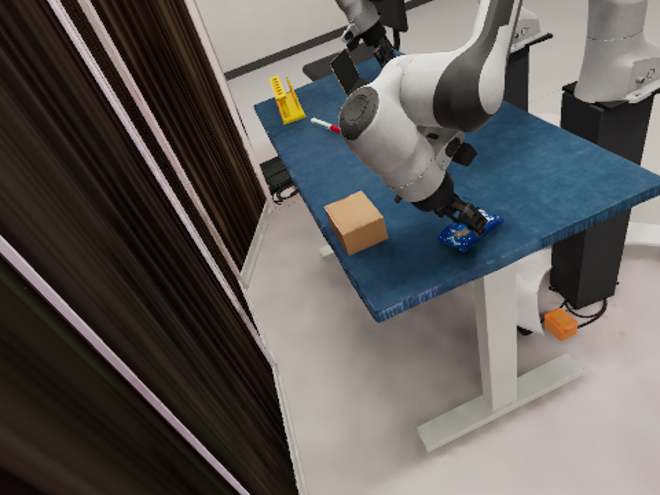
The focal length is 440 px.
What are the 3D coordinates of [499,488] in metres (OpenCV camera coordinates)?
(0.441, 0.626, 1.147)

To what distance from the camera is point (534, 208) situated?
0.84 metres

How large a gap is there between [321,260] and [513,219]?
125.4 cm

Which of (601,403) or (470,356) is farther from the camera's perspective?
(470,356)

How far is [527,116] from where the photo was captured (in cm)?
109.5

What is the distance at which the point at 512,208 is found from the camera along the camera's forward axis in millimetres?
858

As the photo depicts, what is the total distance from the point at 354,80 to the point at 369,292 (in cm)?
63.9

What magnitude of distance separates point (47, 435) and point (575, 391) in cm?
137.2

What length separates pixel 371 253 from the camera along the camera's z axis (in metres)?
0.87

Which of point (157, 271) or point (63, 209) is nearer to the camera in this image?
point (63, 209)

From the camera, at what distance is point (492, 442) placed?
1.24 meters

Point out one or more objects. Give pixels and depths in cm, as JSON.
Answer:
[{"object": "black box", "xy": [345, 76], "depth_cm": 113.8}, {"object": "yellow test tube rack", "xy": [283, 102], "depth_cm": 142.7}, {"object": "orange box", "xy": [560, 318], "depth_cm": 141.3}, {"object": "brown cardboard box", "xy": [344, 215], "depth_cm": 89.0}]

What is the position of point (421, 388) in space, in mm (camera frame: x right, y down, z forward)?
(293, 451, 1417)

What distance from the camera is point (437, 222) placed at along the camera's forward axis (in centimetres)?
88.6

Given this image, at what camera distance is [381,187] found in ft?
3.38

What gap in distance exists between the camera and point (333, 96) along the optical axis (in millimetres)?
1525

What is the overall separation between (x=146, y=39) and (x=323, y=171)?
2.873ft

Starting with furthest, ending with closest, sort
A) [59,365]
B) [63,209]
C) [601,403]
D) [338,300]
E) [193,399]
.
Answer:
[338,300]
[601,403]
[193,399]
[63,209]
[59,365]
